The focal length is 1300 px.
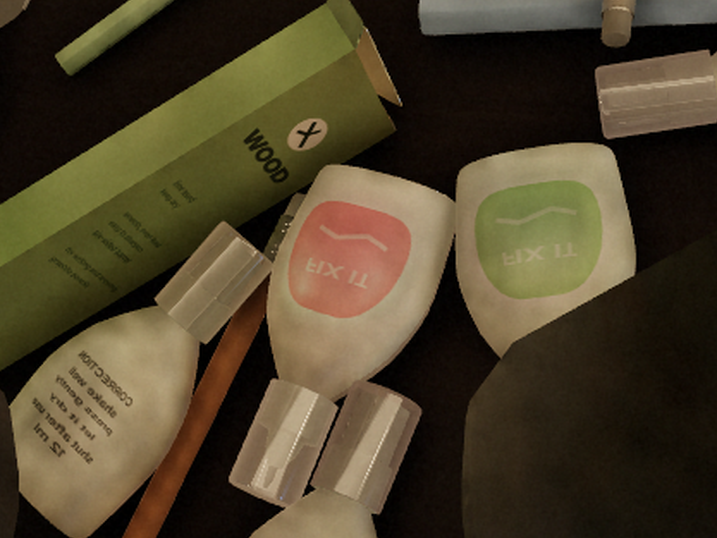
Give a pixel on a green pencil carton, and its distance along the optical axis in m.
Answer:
[43, 281], 0.301 m

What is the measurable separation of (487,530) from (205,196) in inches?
8.69

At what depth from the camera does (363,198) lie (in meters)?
0.294

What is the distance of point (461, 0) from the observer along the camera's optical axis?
0.317m

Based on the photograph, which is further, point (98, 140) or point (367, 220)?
point (98, 140)

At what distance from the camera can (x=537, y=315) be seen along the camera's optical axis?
27.3 cm

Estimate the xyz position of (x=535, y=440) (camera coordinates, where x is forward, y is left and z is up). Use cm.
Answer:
(7.2, -1.0, -0.9)

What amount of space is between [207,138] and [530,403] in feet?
0.723

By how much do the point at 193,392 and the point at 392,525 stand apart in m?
0.059

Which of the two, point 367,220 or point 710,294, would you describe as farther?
point 367,220

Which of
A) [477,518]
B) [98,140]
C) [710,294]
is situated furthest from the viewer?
[98,140]

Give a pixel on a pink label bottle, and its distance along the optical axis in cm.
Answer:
(358, 284), 28.6 cm

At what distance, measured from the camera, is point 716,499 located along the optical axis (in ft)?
0.147

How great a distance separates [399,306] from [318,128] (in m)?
0.049

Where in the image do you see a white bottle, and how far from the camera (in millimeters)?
(109, 379), 291 millimeters

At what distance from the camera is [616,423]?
5.6 cm

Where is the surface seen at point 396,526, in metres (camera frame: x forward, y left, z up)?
(0.285, -0.008, -0.056)

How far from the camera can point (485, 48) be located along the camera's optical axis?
0.324m

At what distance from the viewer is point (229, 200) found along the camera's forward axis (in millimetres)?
311

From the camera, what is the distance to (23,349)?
322 millimetres
